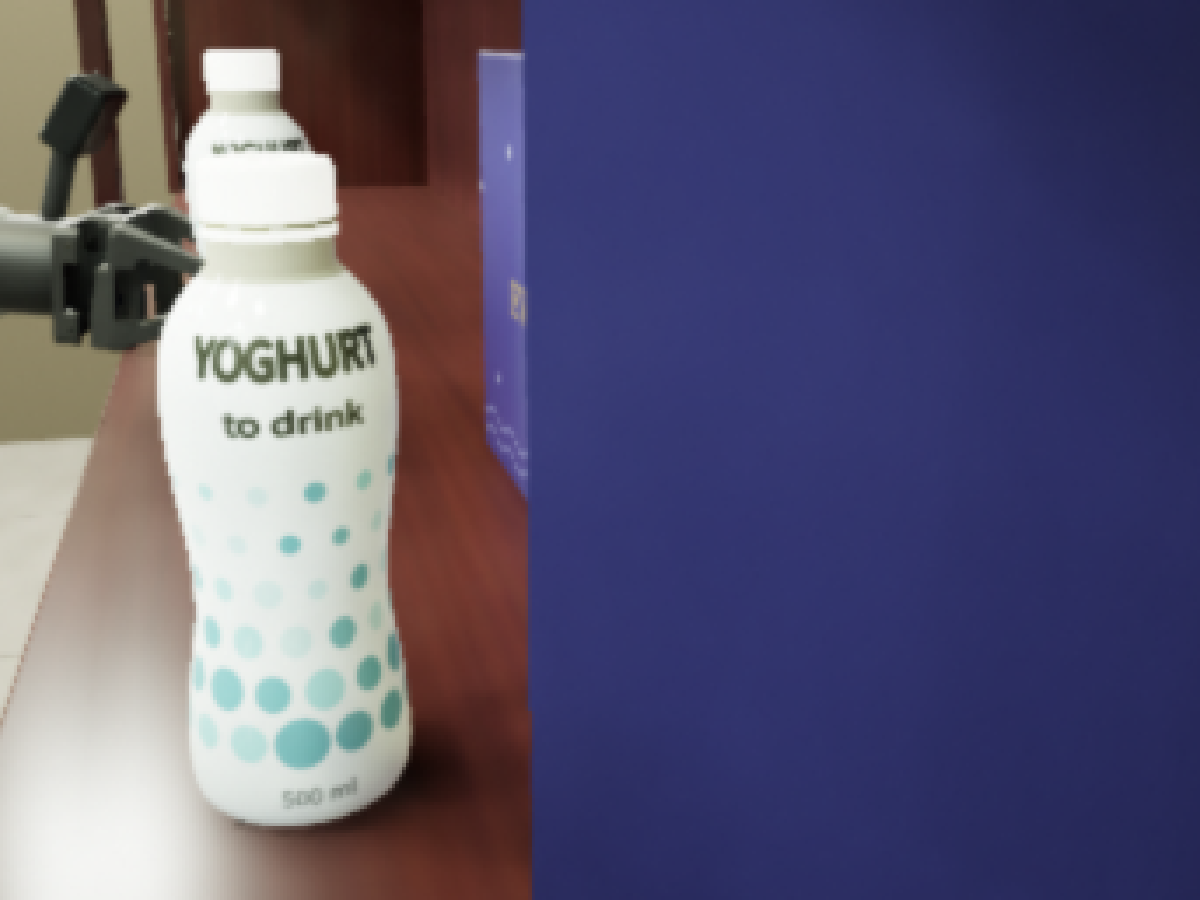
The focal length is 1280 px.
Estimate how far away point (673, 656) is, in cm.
27.8
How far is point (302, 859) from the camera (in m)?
0.386
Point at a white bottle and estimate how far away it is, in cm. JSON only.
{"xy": [257, 362], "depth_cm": 35.6}
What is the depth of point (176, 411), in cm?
36.7
